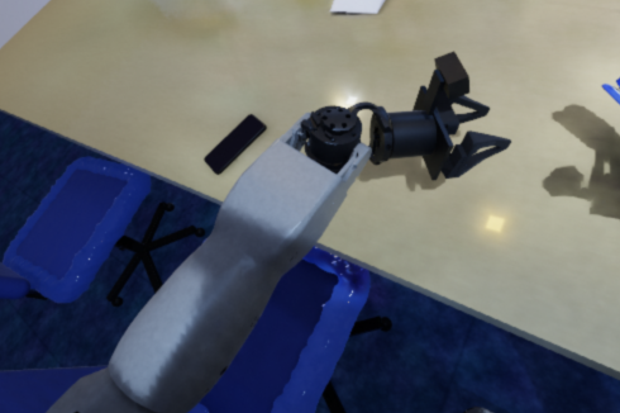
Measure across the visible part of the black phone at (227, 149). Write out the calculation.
Real size ≈ 15.4 cm
Edge pixels: (210, 167), (259, 120)
Apparent size = √((259 - 210)² + (167 - 120)²) = 68 px
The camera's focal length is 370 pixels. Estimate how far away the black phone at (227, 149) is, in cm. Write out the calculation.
Distance = focal length × real size / apparent size = 370 × 15.4 / 68 = 83.8 cm
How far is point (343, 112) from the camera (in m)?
0.420
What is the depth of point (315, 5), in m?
1.032
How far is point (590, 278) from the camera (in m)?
0.464
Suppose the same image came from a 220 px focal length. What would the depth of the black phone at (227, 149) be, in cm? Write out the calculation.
Distance = focal length × real size / apparent size = 220 × 15.4 / 68 = 49.8 cm
